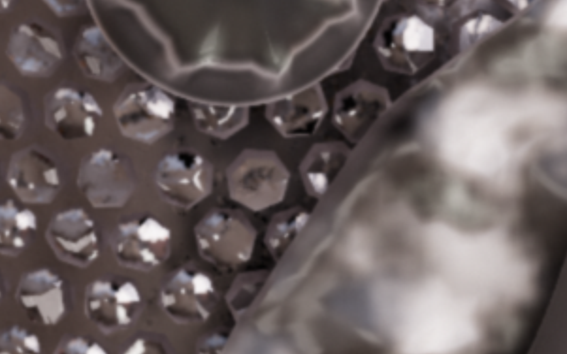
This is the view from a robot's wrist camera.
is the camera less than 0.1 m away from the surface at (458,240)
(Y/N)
N
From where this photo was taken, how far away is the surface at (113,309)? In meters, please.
The surface at (113,309) sits about 0.194 m away.
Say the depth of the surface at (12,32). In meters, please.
Approximately 0.196 m.
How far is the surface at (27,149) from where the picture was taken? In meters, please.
About 0.199 m.
